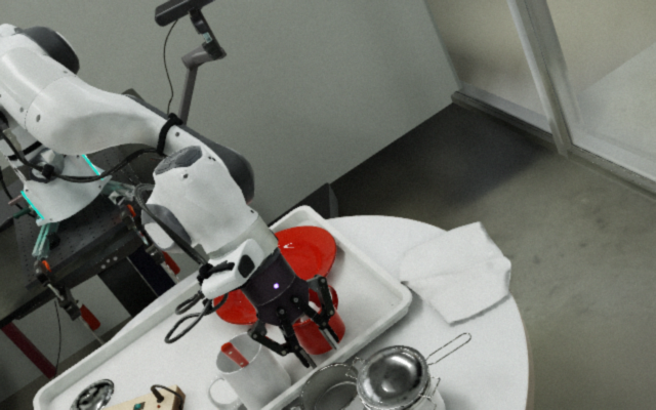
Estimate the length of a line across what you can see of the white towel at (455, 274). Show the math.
True size: about 15.6 cm
Endpoints: (416, 294), (501, 252)
Size in the image = sqrt((501 - 416)^2 + (294 - 252)^2) = 95 px
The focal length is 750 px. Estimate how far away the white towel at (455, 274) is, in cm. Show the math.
Distance from the camera = focal length * true size / size in the image = 750 * 15.6 / 95 = 123.2 cm
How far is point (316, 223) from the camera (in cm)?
148.5
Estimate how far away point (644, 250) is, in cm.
207.7
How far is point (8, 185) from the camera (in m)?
2.10
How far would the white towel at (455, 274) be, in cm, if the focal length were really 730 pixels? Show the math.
Distance from the camera = focal length * true size / size in the image = 730 * 15.6 / 95 = 119.9 cm
